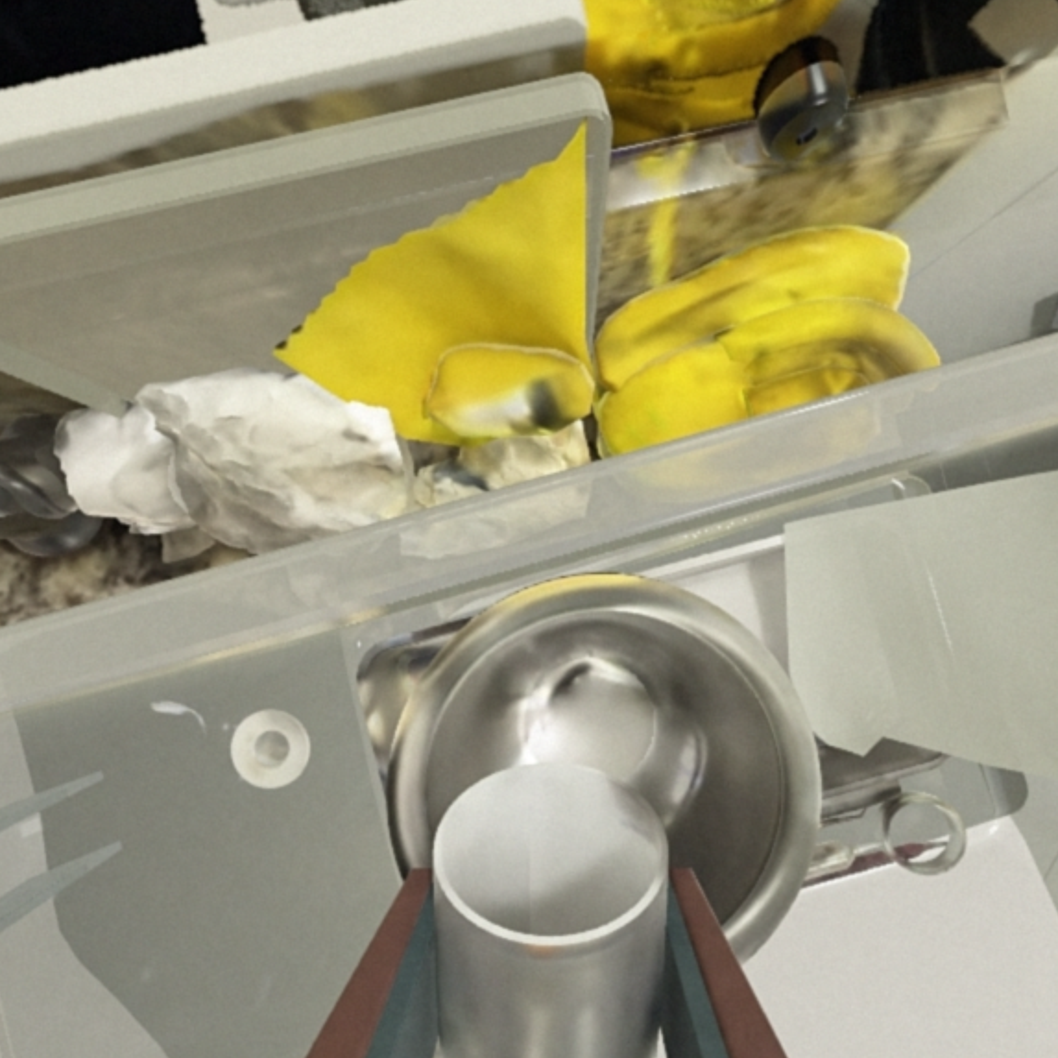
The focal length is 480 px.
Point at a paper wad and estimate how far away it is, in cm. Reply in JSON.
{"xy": [102, 480], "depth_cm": 18.1}
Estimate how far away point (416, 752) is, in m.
0.122
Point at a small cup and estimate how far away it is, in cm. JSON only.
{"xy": [553, 1027], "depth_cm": 6.0}
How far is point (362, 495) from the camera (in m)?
0.193
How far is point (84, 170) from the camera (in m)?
0.116
